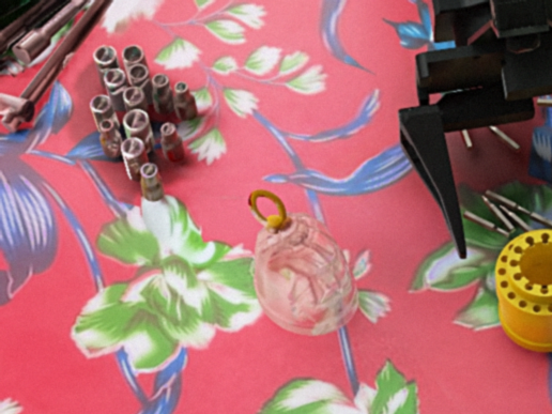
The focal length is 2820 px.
What is the depth value of the translucent dome? In m, please. Digits only. 1.42
Planning a pinch grasp on the translucent dome: how wide is it? In m, please. Digits only. 0.05
Please determine how far apart the metal rod at pixel (x=33, y=47) and the translucent dome at pixel (x=291, y=276) are. In m, please. Digits only. 0.23
